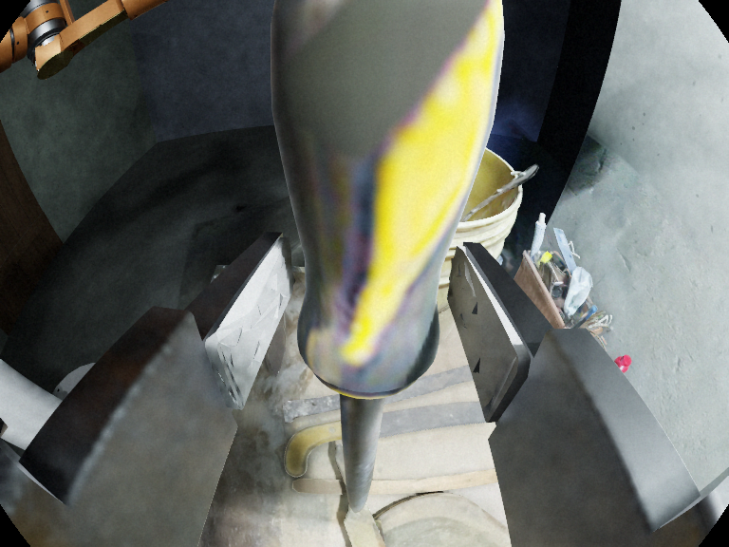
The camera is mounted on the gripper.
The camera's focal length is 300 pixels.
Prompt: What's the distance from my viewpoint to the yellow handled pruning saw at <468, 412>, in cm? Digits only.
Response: 51.7

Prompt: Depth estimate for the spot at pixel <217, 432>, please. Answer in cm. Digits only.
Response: 3.6

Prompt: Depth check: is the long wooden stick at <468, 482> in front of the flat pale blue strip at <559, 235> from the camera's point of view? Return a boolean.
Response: True

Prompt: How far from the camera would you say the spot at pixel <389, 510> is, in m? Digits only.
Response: 0.377

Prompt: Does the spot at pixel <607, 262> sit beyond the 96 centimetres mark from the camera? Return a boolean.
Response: False

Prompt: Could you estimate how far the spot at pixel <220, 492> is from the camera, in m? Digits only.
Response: 0.396

